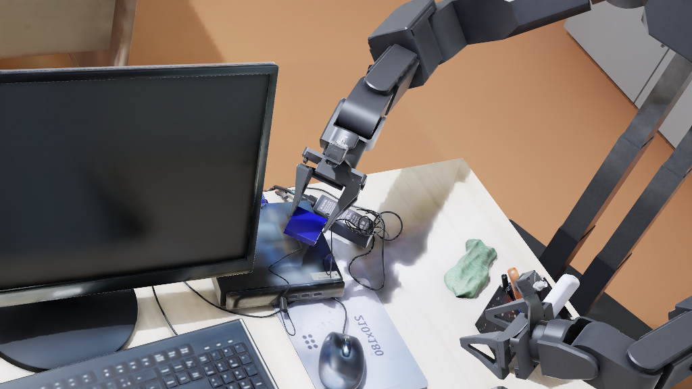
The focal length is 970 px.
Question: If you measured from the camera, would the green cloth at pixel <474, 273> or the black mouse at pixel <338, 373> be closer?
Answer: the black mouse

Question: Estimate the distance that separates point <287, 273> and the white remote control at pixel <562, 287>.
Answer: 42 centimeters

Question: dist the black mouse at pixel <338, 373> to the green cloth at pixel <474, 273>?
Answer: 35 centimeters

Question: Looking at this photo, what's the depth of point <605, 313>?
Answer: 238 centimeters

